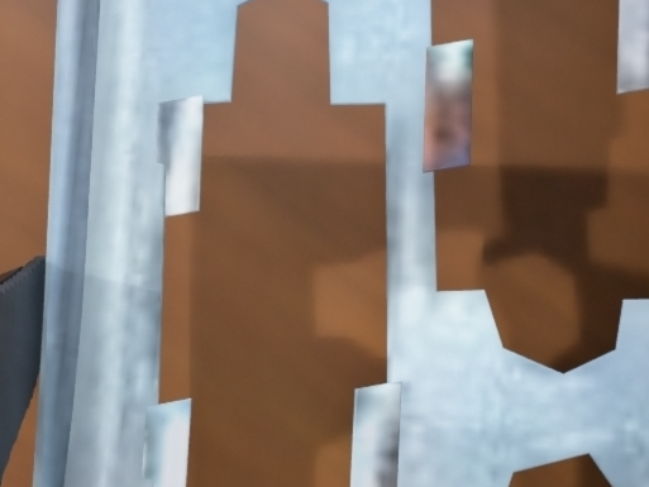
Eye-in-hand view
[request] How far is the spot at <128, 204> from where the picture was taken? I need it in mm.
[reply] Approx. 103 millimetres
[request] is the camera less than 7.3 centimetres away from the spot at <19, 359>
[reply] No
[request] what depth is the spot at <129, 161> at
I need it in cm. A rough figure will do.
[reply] Approx. 10 centimetres
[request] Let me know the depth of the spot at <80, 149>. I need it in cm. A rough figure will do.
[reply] Approx. 10 centimetres
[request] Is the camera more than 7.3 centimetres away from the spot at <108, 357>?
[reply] Yes
